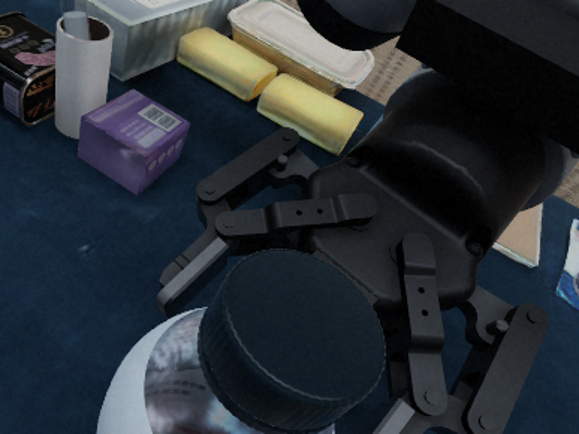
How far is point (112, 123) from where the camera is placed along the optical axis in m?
0.355

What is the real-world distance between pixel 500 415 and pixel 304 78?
462 mm

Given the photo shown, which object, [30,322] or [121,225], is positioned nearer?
[30,322]

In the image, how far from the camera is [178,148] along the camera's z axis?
40.7 centimetres

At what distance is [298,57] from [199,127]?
6.19 inches

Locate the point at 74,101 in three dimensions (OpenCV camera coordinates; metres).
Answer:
(-0.187, -0.101, 0.360)

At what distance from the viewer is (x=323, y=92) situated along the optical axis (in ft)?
1.882

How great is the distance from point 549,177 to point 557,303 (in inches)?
12.83

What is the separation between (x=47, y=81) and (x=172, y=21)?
0.185 metres

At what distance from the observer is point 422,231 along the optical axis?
0.695 feet

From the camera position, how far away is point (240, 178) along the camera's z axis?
8.16 inches

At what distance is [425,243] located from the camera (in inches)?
7.84

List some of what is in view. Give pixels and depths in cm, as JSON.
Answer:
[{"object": "yellow sponge", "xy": [314, 108], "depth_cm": 52.3}, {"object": "purple box", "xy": [112, 145], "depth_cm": 35.0}, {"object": "black tin can", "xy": [23, 86], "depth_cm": 33.9}]

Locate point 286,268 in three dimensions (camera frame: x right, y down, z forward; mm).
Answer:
(-2, 11, 99)

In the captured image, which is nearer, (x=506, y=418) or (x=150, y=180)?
(x=506, y=418)

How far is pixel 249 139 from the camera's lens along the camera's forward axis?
494 mm

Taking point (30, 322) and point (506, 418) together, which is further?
point (30, 322)

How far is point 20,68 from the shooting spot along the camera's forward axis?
0.347 m
